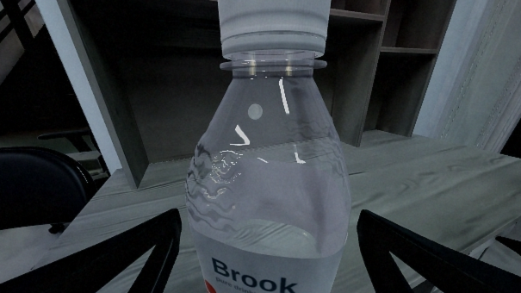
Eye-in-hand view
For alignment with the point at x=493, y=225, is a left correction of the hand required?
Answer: No
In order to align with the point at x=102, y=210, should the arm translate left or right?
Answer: Left
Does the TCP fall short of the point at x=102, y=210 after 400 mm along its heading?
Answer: No
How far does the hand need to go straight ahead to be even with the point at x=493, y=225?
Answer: 128 mm
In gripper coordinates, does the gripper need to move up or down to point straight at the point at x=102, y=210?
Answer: Down
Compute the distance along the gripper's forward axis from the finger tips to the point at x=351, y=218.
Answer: 142 mm
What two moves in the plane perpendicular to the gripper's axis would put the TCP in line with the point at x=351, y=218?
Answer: Right by 138 mm, down by 131 mm
